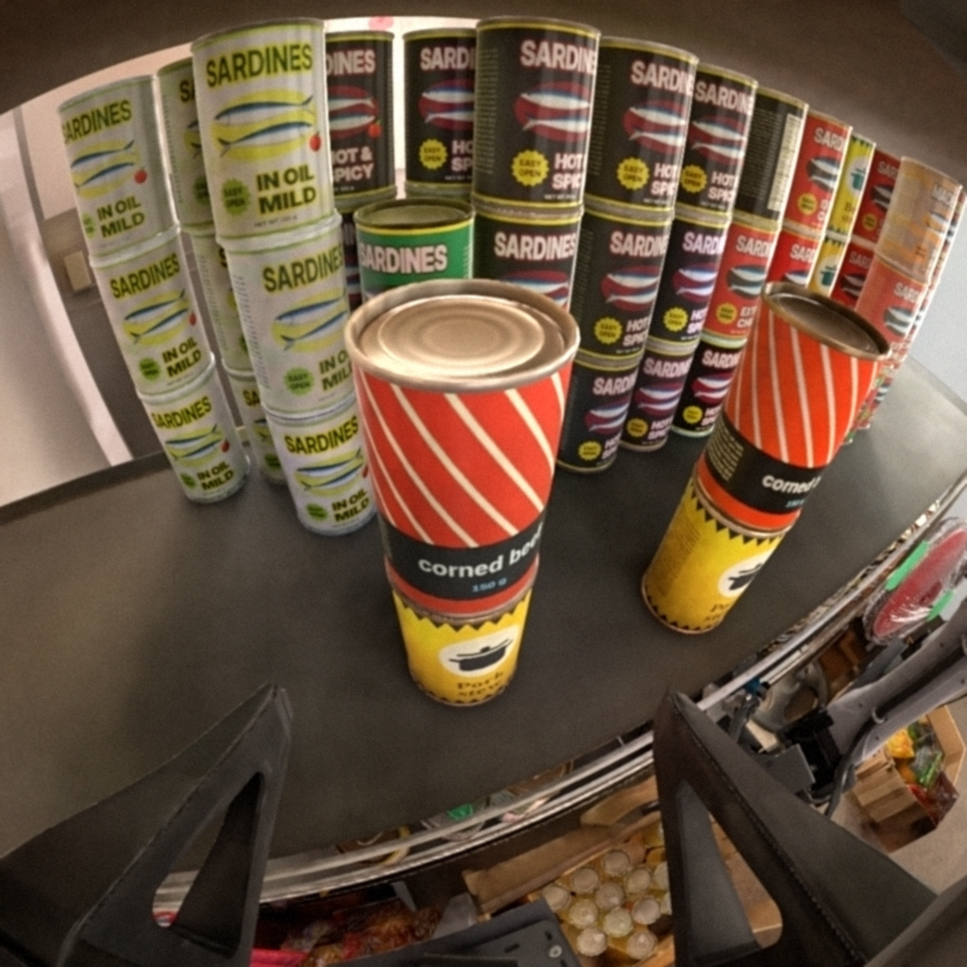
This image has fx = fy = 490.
**Question:** Tell me how far into the scene the green white sardine can near 250,87 sits, measured from the camera. (in mm)
**Answer:** 114 mm

**Question:** The gripper should point straight at the red orange corned beef can near 814,354. How far must it move in each in-plane direction? (in mm)
**Answer:** right by 105 mm / up by 66 mm

**Question:** Is the gripper going to be short of the surface at 856,560 even after moving 70 mm in the direction it points? Yes or no?
**Answer:** yes

**Question:** Which direction, left or right, aligns the end effector with the black sardine can near 542,128?
**Answer:** right

**Question:** For the fingertips to meet the red orange can near 489,414, what sideways, vertical and forward/back shift is required? (in mm)
**Answer:** right by 3 mm / up by 56 mm / forward by 28 mm

